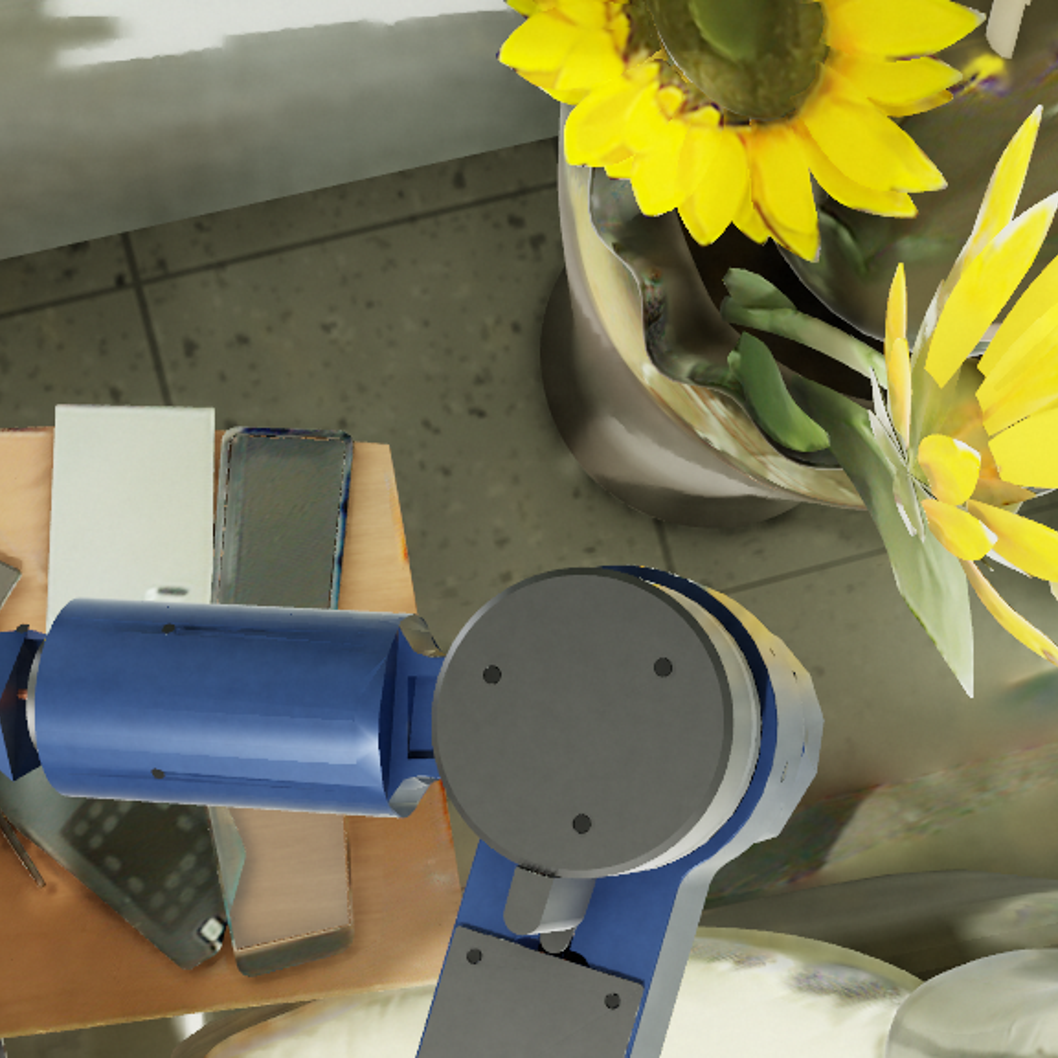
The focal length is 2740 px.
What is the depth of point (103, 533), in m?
1.254
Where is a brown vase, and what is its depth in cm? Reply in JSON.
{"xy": [967, 324], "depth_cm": 107.0}
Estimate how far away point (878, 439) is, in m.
1.121
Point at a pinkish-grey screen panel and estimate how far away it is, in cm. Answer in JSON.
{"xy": [259, 886], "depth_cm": 124.7}
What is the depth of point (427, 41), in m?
1.721
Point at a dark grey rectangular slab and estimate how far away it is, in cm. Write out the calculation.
Location: (296, 542)
Edge pixels: (216, 512), (346, 522)
Size in pixels = √((346 − 216)² + (522 − 512)²) = 130 px
Actual size ≈ 5.9 cm
Depth = focal length × actual size / size in pixels = 2740 × 5.9 / 130 = 124.4 cm
